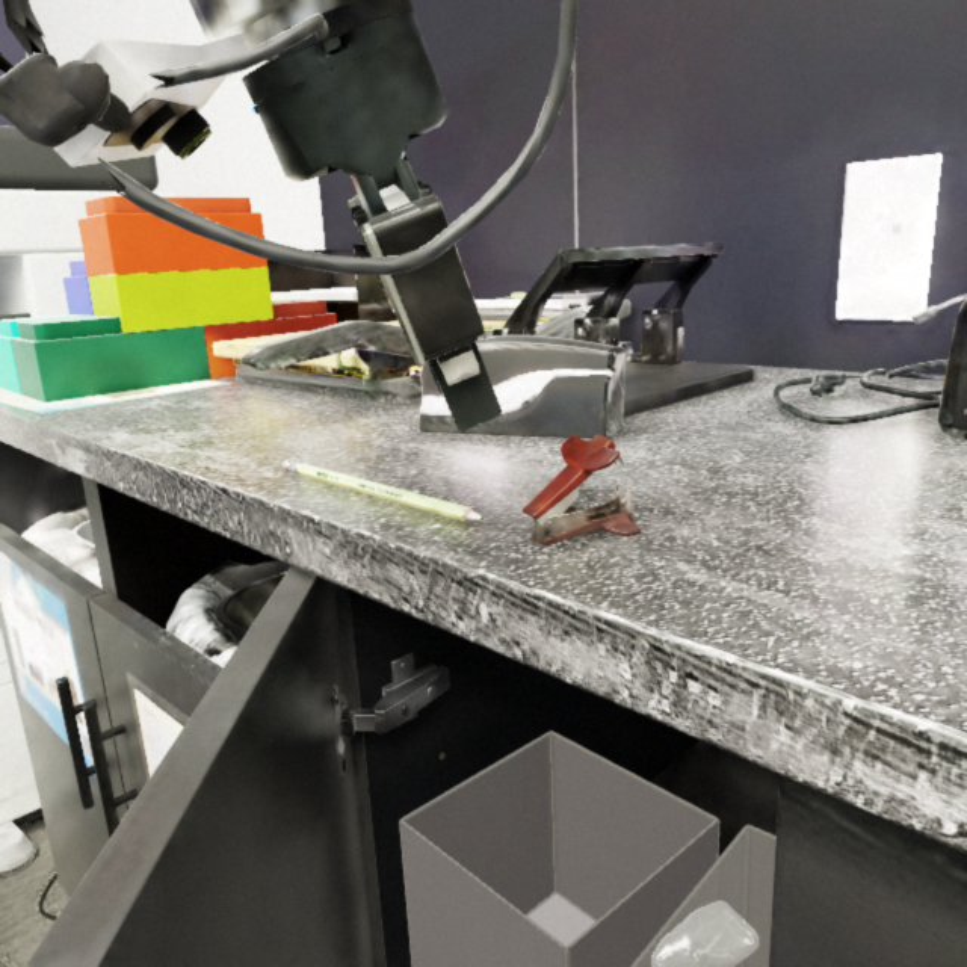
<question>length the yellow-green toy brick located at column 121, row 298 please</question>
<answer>The span of the yellow-green toy brick located at column 121, row 298 along its longest direction is 8.2 inches.</answer>
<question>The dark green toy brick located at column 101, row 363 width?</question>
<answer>The real width of the dark green toy brick located at column 101, row 363 is roughly 3.4 inches.</answer>
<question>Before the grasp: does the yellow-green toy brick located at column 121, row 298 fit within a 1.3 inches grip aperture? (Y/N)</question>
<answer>N</answer>
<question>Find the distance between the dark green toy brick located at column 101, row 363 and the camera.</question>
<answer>The dark green toy brick located at column 101, row 363 sits 36.0 inches from the camera.</answer>
